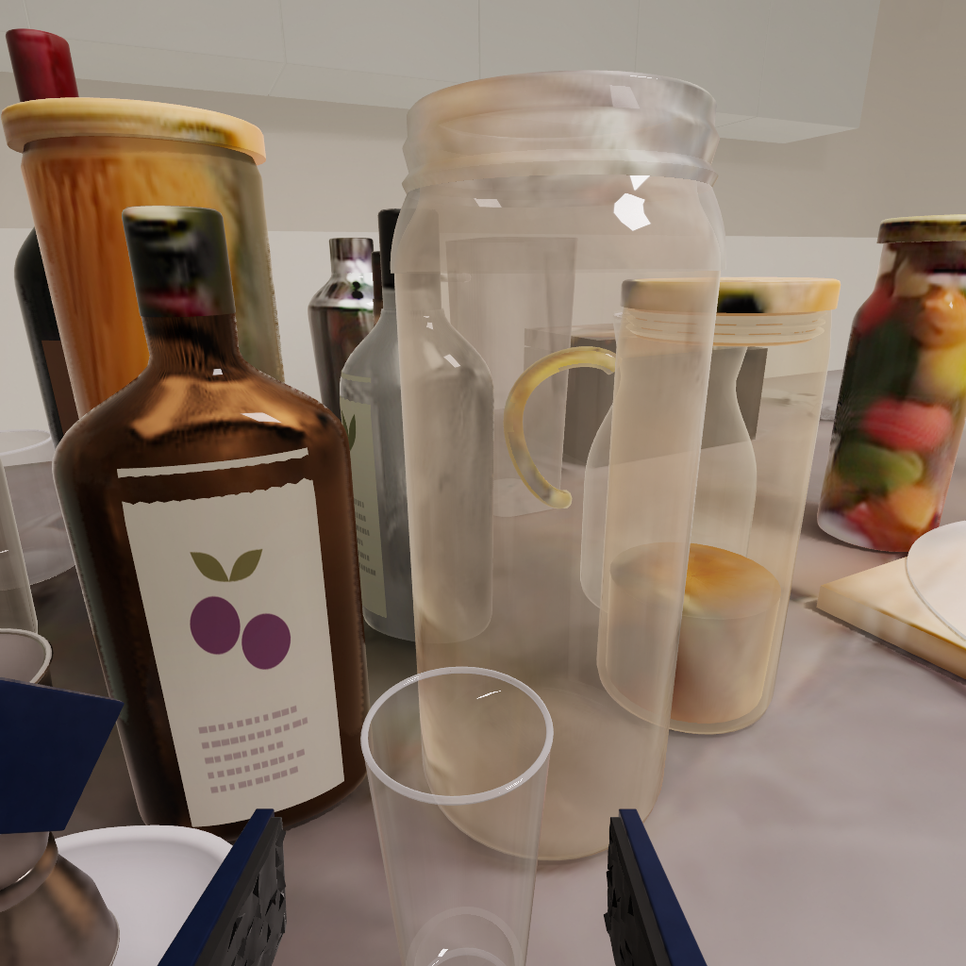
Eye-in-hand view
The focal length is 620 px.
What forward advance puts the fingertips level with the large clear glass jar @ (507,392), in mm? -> around 57 millimetres
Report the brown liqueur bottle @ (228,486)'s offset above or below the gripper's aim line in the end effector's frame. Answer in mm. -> up by 71 millimetres
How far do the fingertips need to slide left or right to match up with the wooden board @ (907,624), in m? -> right by 0.248 metres
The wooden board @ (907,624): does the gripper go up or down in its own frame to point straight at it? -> down
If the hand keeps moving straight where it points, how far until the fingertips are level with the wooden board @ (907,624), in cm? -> around 22.1 centimetres
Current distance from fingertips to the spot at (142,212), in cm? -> around 19.1 centimetres
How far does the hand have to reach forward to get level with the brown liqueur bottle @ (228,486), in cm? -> around 7.6 centimetres
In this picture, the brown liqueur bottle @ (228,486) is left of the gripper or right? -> left
